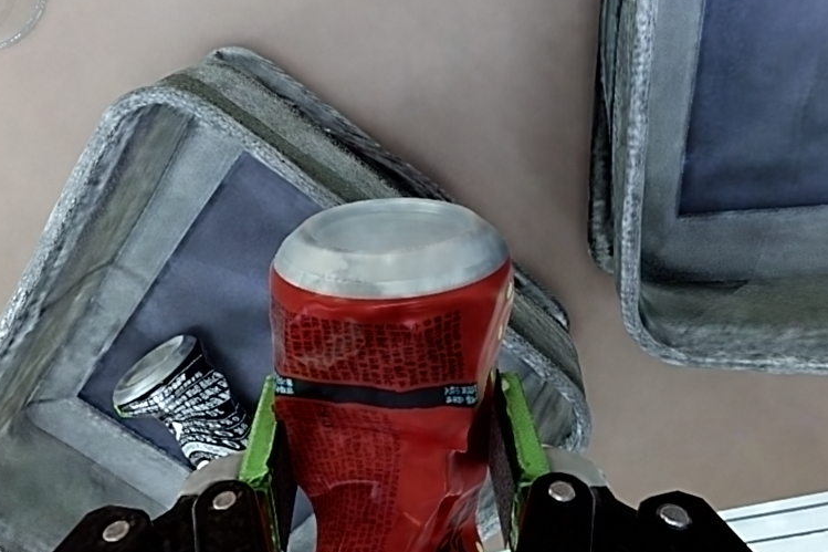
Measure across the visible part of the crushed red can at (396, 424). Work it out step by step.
Actual span ≈ 4.9 cm
Opposite edges: (285, 422), (489, 427)
Span in the image = sqrt((489 - 285)^2 + (427 - 422)^2) = 204 px
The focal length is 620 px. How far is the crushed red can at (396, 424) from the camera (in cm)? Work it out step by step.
Distance from the camera = focal length * actual span / span in the image = 620 * 4.9 / 204 = 14.9 cm
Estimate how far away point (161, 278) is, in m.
0.339
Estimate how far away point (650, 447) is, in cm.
35.0
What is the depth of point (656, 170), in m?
0.261
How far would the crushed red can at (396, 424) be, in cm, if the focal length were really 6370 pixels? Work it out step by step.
Distance from the camera = focal length * actual span / span in the image = 6370 * 4.9 / 204 = 153.0 cm
